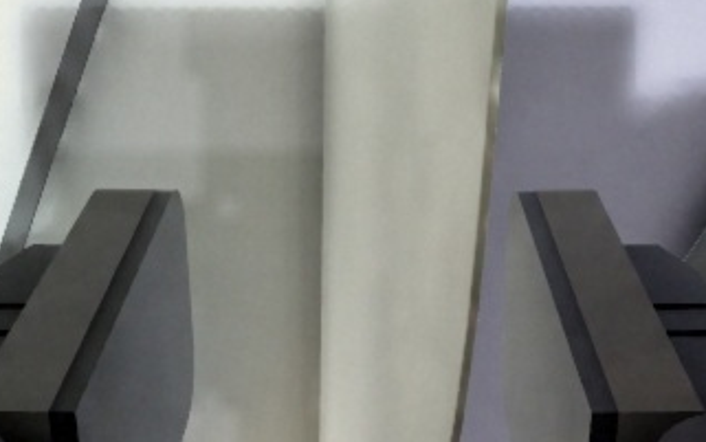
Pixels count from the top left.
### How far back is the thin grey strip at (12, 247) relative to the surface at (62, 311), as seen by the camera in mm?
Looks like 126 millimetres.

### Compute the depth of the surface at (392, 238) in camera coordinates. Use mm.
About 162 millimetres from the camera.

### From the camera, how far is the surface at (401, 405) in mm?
It's roughly 158 millimetres from the lens.

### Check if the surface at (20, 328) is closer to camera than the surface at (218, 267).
Yes.

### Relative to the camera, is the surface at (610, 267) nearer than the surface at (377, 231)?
Yes.

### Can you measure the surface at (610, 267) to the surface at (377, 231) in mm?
Roughly 84 millimetres.

